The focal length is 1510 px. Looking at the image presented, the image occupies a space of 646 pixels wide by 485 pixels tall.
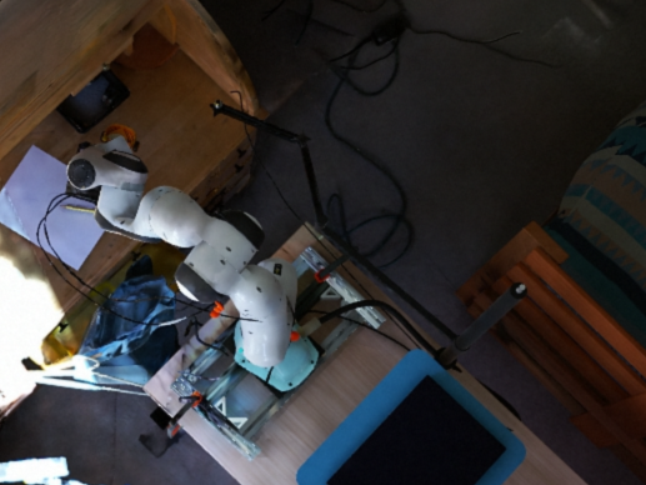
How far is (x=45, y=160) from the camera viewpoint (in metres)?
3.898

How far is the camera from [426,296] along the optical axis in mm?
4719

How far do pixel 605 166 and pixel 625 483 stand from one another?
1.046 meters

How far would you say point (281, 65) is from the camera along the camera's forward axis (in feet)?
15.837

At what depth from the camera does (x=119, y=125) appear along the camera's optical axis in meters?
3.776

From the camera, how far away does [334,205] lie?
474.9 cm

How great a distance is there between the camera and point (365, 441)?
3.604 metres

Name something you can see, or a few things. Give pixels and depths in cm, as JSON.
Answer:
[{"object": "blue framed screen", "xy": [420, 475], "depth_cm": 359.7}, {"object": "black tray", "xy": [83, 101], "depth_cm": 393.9}]

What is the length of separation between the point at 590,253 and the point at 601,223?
0.306ft

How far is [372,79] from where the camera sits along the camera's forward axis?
15.906 ft

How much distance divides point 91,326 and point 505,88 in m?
1.725

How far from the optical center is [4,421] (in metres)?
4.317

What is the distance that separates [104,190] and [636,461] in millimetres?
1921

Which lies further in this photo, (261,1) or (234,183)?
(261,1)

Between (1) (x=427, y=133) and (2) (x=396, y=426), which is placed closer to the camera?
(2) (x=396, y=426)

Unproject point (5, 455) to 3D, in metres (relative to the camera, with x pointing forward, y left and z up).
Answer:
(4.490, 0.944, -0.634)

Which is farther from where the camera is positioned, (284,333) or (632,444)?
(632,444)

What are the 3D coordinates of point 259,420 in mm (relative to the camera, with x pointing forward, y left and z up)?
(3819, 161, -449)
